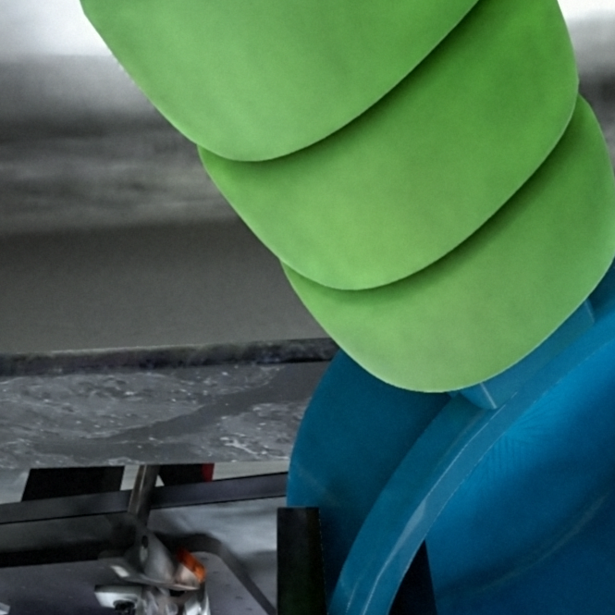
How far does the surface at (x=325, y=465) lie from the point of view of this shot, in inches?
around 4.6 in

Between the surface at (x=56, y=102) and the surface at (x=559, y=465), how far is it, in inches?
around 12.6 in

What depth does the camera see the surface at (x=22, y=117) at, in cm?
around 38.3 cm

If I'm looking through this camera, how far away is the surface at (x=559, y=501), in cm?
around 17.9 cm

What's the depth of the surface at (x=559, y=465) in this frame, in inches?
around 6.8 in

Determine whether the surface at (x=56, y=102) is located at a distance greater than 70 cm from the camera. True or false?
false

